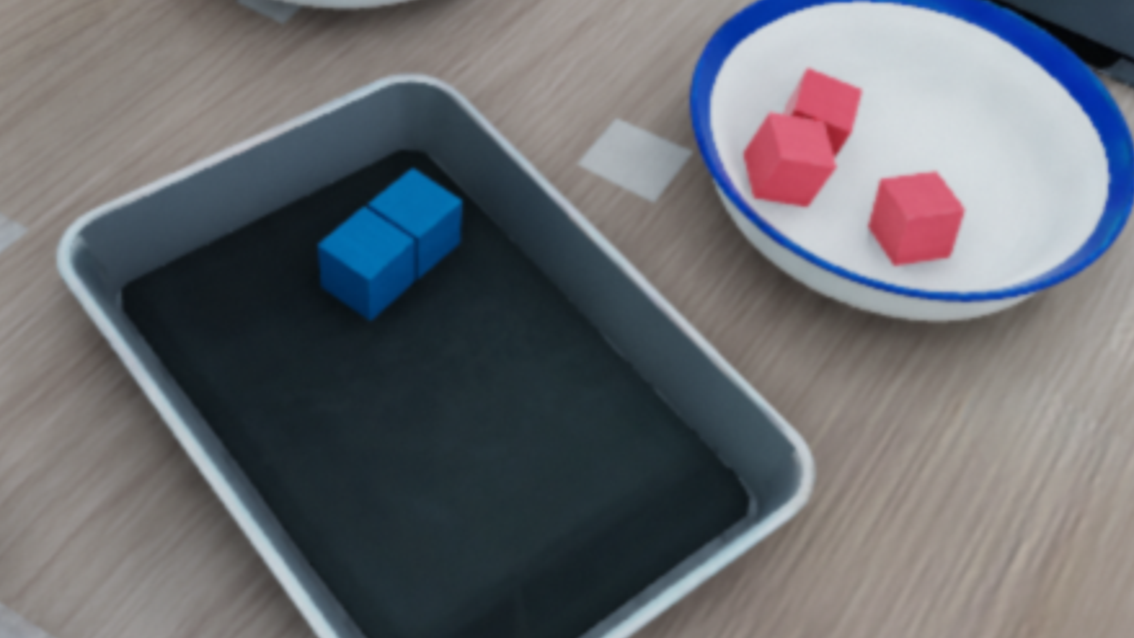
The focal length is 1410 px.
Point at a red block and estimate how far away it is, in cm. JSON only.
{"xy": [923, 226], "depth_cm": 43.7}
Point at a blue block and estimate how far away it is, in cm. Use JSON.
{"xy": [437, 236], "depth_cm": 42.7}
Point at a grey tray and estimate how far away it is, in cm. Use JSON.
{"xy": [755, 432], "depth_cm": 39.1}
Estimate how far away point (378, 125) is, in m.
0.457
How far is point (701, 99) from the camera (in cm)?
44.7
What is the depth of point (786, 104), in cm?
48.3
